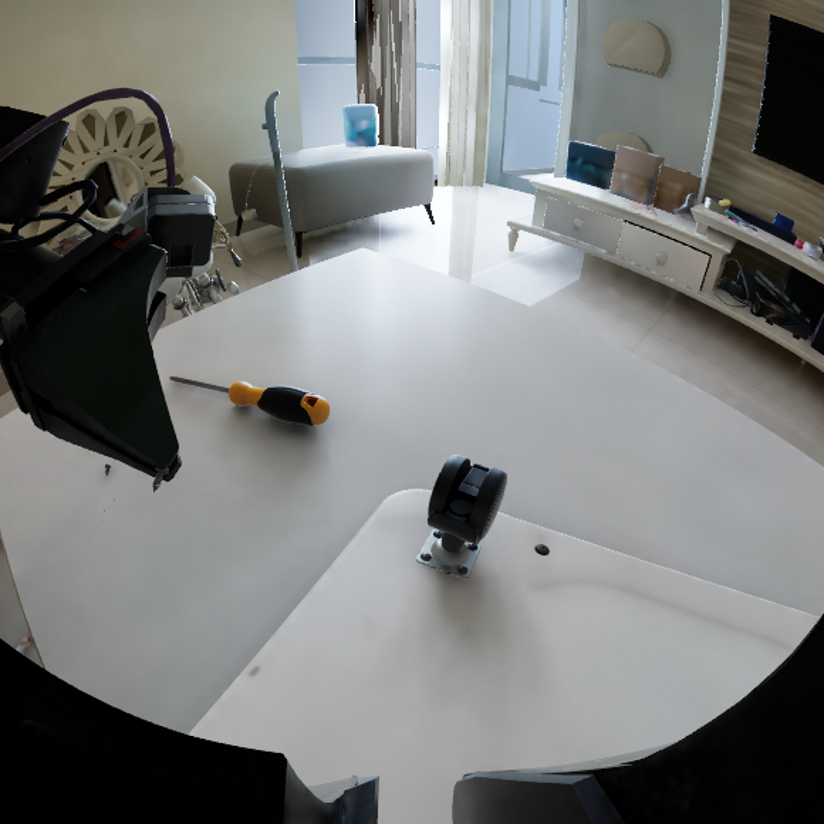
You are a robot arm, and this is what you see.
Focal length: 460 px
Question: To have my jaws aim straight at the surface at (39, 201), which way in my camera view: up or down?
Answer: Up

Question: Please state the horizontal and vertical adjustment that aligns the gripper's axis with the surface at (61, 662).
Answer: Left: 22.6 centimeters, down: 9.4 centimeters

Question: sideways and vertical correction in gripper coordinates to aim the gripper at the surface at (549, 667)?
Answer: Right: 8.2 centimeters, down: 5.2 centimeters

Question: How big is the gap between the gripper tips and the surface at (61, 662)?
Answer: 29.9 centimeters

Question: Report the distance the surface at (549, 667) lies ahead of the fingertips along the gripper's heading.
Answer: 12.7 centimeters

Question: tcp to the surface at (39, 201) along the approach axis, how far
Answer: 11.5 centimeters

